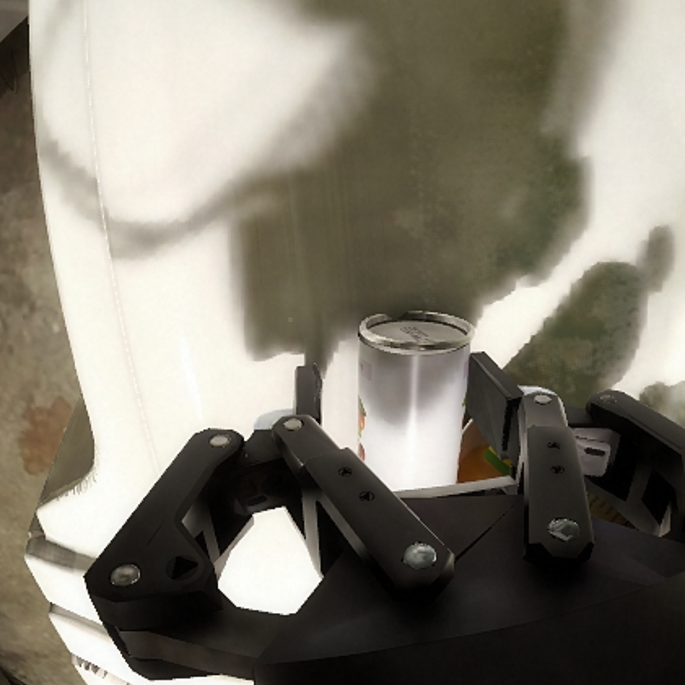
> Depth of the small can @ column 435, row 360 from the viewer? (Unit: centimeters)
15.4
> The point at column 630, row 36 and the point at column 303, row 143: which one is nearer to the camera?
point at column 303, row 143
> Is the point at column 282, row 583 set back farther from the camera than the point at column 654, row 475?
Yep
> Kindly provide the distance between the point at column 282, row 583 and the small can @ column 435, row 360. (Unit: centimeters)
13.6
> is the point at column 628, row 215 behind the point at column 21, row 248 depth-wise
Nope
> Give me the depth of the point at column 127, row 415. (Unit: centimeters)
19.4
